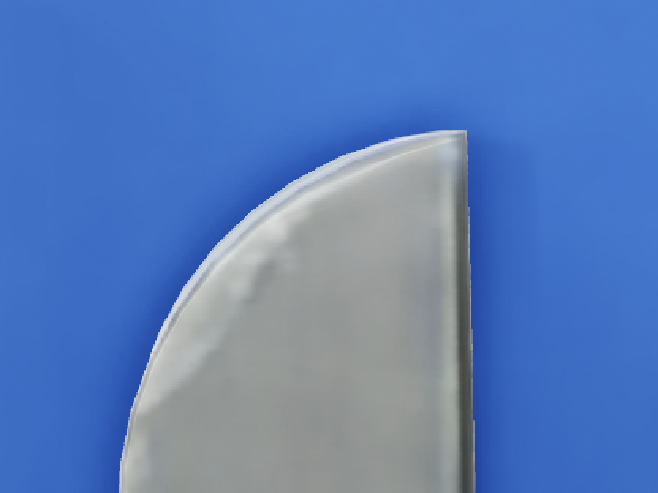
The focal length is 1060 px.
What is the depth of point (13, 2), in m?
0.159
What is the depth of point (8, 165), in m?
0.160
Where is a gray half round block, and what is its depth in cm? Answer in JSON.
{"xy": [328, 416], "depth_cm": 14.3}
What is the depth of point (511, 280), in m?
0.164
